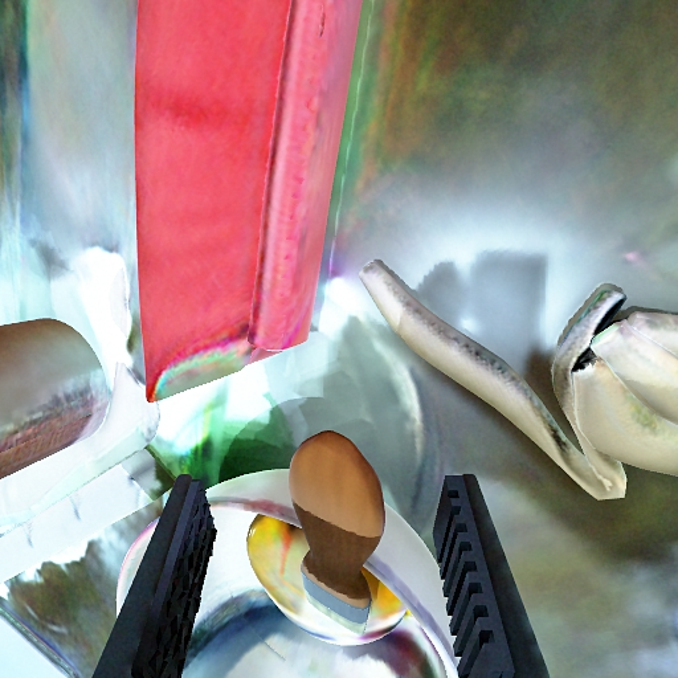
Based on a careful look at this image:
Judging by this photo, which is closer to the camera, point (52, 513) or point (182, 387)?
point (182, 387)

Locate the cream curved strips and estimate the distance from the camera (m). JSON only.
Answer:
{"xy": [623, 412], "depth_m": 0.159}

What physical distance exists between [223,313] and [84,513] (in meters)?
0.18

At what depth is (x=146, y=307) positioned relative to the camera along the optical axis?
0.20 metres

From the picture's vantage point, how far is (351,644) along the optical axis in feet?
0.73

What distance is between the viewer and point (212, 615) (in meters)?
0.23

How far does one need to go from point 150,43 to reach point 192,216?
6.4 centimetres

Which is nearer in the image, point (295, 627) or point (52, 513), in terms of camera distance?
point (295, 627)

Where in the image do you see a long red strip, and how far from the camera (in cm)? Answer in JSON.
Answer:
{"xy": [260, 200], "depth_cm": 17.1}

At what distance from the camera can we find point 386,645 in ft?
0.72

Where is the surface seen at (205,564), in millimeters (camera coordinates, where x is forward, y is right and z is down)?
(105, -31, 53)

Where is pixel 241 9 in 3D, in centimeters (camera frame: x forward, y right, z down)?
(15.5, -3.4, -11.5)

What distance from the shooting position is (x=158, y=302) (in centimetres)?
19.3

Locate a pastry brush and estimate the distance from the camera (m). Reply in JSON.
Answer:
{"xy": [333, 472], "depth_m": 0.079}

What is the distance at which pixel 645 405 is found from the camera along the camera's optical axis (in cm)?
16.2

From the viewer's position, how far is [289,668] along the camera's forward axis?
0.23 m

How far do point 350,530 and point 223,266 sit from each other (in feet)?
0.40

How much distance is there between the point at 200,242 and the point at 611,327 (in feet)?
0.52

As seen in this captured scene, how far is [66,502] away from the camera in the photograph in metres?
0.28

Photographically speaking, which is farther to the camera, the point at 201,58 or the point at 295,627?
the point at 295,627
